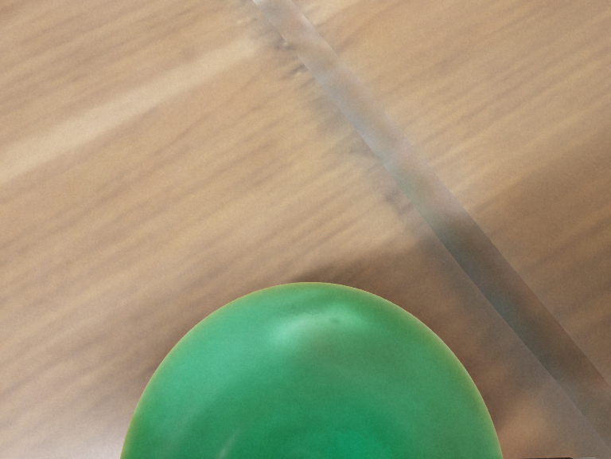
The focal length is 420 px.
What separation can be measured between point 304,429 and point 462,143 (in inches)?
4.98

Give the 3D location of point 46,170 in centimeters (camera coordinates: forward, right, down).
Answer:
(15.4, -9.5, -2.2)

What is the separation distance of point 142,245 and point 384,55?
4.65 inches

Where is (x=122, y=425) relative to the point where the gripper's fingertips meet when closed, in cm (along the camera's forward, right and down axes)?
(4.7, -5.6, 0.9)

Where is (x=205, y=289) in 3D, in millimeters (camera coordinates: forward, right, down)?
(141, -34, 20)

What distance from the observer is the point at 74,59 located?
0.550 ft

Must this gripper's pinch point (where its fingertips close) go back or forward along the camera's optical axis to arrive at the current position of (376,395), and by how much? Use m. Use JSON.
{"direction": "back", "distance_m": 0.017}

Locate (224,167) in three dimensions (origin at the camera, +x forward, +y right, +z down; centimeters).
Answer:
(15.4, -3.0, -2.3)

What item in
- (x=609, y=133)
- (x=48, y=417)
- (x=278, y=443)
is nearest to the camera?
(x=278, y=443)

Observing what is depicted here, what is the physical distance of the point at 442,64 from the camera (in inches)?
6.57

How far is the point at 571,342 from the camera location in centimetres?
13.6

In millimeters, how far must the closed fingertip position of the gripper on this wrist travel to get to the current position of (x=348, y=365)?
34

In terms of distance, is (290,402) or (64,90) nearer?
(290,402)

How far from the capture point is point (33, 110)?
16.1 cm

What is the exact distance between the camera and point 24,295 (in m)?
0.14

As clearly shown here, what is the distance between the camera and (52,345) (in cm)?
13.6

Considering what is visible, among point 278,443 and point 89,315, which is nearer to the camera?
point 278,443

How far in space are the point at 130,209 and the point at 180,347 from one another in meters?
0.09

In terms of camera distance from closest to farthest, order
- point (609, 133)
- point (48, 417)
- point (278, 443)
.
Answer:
point (278, 443) → point (48, 417) → point (609, 133)

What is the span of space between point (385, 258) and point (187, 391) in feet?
0.30

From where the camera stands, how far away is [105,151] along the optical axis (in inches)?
6.13

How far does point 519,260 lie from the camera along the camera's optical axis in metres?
0.14

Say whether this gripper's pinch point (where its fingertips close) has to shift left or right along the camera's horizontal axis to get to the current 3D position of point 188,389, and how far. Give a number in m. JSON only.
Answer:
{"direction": "left", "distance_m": 0.019}

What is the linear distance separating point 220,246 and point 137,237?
0.03m

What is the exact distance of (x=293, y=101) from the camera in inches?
6.37

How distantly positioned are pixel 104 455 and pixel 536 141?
18.1 cm
